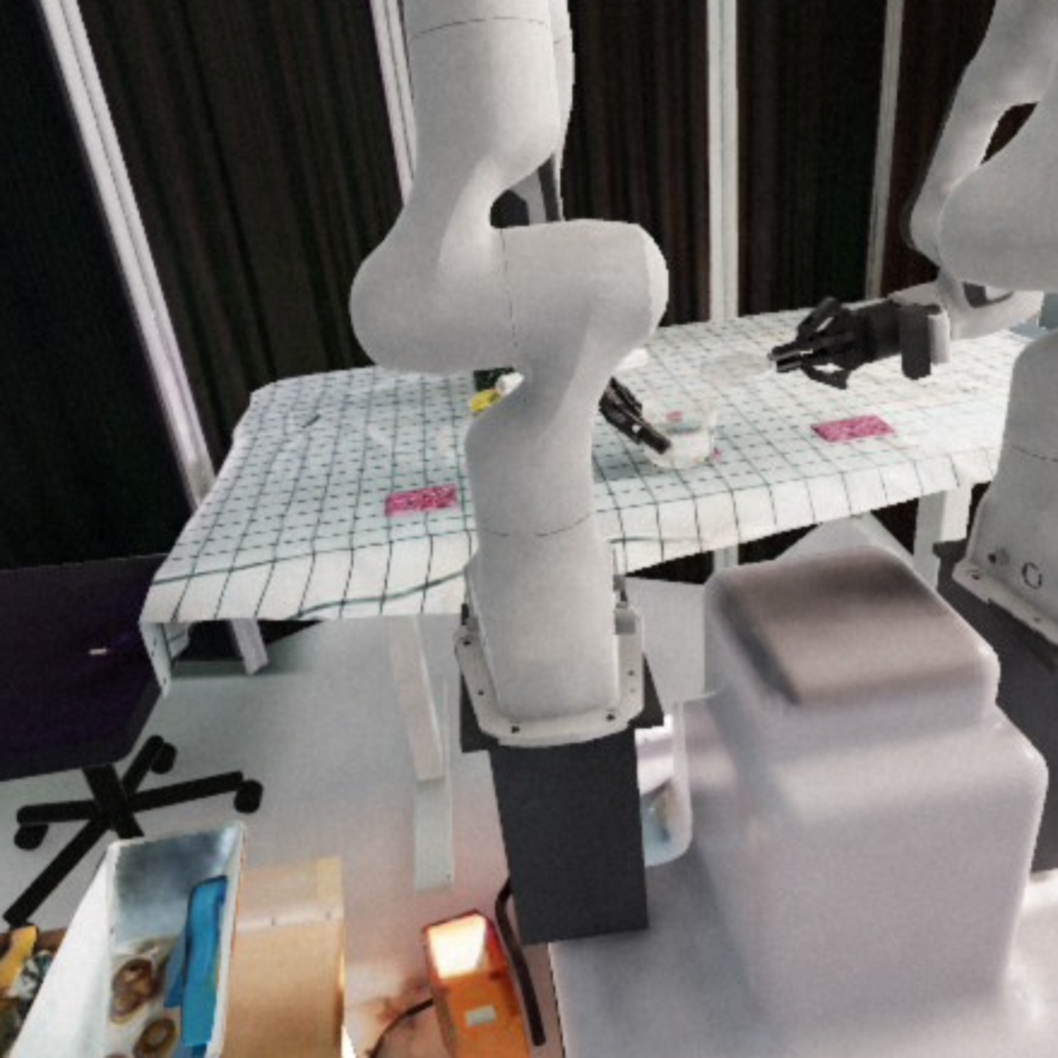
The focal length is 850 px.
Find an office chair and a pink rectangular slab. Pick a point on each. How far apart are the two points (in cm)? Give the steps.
Office chair: pixel (78, 679), depth ≈ 126.6 cm
Pink rectangular slab: pixel (424, 501), depth ≈ 110.9 cm
Gap across the image ≈ 60.4 cm
Depth gap = 126.6 - 110.9 = 15.7 cm
Straight-line distance = sqrt(gap across the image^2 + depth gap^2) = sqrt(60.4^2 + 15.7^2) = 62.4 cm
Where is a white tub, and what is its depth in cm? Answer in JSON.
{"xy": [114, 919], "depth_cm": 122.5}
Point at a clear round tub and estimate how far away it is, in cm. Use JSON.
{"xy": [688, 436], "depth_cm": 109.8}
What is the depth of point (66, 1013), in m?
1.007
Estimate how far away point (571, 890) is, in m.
0.882
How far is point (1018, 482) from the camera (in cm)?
77.8
